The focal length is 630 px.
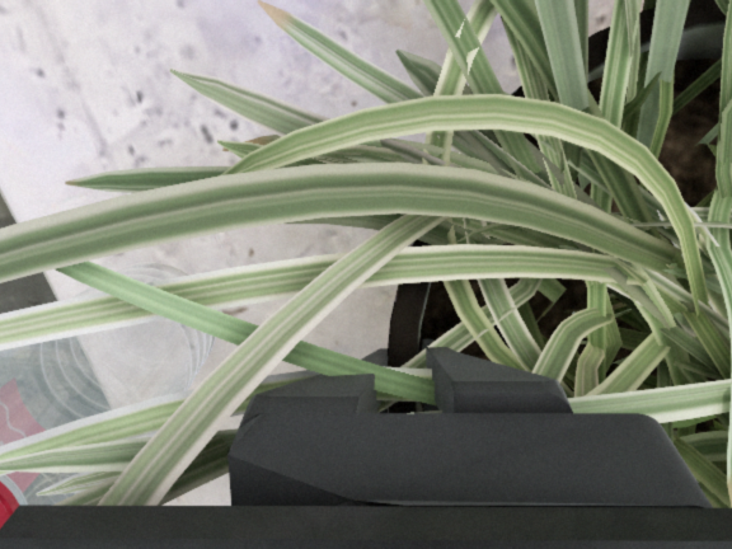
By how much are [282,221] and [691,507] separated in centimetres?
8.3

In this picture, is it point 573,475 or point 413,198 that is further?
point 413,198

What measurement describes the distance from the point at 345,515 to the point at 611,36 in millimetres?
126

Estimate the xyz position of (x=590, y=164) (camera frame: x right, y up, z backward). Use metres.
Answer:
(0.055, 0.027, -0.152)

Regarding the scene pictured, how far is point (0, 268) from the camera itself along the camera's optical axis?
12.0 cm

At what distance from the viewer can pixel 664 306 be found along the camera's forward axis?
0.16 metres

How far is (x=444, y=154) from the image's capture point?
0.492 ft

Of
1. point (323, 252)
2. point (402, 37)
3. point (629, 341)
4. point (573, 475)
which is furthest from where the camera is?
point (323, 252)

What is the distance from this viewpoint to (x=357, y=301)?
337 millimetres

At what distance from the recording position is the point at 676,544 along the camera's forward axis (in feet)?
0.25

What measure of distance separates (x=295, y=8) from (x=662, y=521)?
0.937 ft

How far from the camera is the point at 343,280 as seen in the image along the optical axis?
0.427 feet

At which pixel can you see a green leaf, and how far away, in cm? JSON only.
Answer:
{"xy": [566, 36], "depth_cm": 12.6}

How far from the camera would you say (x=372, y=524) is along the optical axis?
3.18 inches

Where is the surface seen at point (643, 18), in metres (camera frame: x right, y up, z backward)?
(0.069, 0.063, -0.153)

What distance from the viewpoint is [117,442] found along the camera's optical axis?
12.1cm

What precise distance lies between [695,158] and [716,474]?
9.4 cm

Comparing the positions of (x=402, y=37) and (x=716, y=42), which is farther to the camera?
(x=402, y=37)
